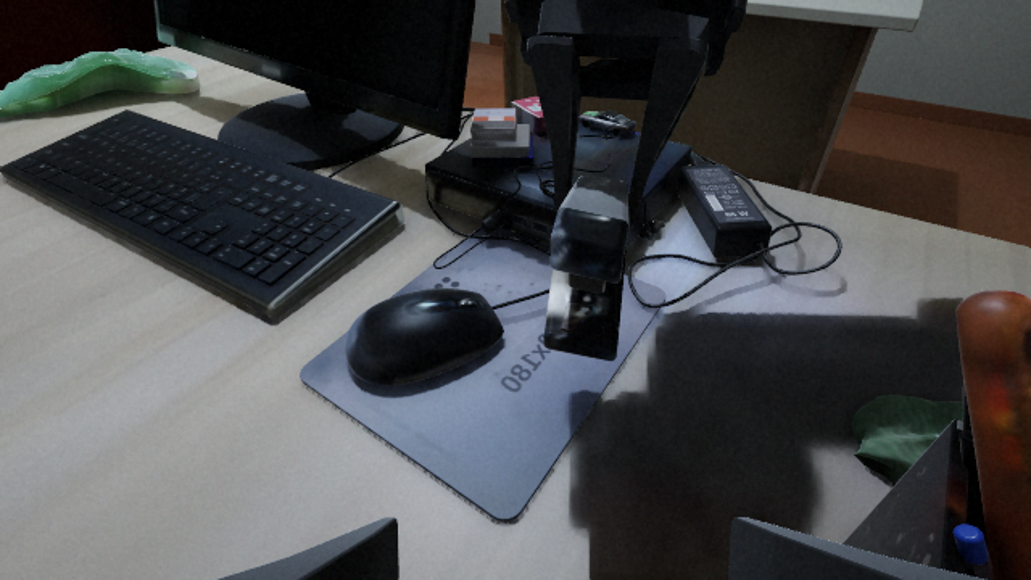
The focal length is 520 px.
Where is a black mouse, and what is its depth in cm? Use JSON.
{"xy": [400, 345], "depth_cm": 32.0}
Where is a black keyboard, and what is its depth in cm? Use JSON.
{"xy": [284, 223], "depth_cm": 45.0}
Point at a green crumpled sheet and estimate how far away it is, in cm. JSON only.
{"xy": [116, 66], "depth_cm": 70.2}
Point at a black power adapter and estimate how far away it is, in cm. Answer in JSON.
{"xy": [703, 181], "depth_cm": 46.6}
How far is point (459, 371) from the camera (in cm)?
33.7
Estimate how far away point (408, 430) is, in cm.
30.4
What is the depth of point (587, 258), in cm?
17.4
